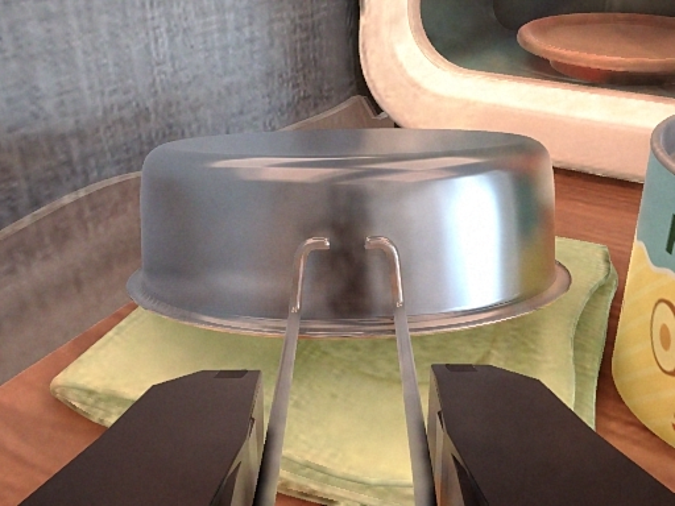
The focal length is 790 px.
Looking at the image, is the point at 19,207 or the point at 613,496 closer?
the point at 613,496

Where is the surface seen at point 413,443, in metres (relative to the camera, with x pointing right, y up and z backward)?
(0.008, -0.020, -0.083)

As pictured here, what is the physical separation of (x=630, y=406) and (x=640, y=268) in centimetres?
3.1

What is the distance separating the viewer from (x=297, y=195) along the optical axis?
0.435 feet

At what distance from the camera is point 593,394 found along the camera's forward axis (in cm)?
16.5

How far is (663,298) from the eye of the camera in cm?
15.2

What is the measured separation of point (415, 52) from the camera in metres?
0.297

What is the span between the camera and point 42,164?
0.196m

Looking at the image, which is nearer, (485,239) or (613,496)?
(613,496)

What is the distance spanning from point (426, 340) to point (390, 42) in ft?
0.514

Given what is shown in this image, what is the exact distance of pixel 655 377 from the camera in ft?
0.518

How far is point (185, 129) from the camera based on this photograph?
0.239 meters

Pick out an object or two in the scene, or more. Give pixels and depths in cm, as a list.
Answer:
- saucepan (429, 243): 13.5 cm

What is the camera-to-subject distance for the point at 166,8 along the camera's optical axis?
220 mm

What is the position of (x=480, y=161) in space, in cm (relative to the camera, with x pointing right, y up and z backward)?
(2.5, 1.6, -13.9)

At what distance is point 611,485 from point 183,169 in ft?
0.333

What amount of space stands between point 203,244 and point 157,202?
0.053 ft

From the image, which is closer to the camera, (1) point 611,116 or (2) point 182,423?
(2) point 182,423
